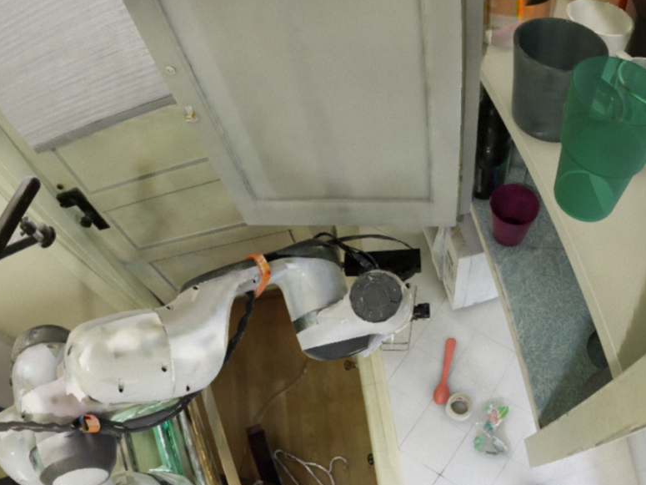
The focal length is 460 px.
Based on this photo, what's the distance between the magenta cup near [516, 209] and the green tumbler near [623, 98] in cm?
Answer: 40.1 cm
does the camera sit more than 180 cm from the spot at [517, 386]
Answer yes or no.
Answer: No
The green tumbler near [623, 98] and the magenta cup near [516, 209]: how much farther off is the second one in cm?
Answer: 39.0 cm
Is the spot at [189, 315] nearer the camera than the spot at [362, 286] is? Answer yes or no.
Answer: Yes
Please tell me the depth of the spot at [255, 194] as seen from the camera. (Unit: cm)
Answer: 79.5 cm
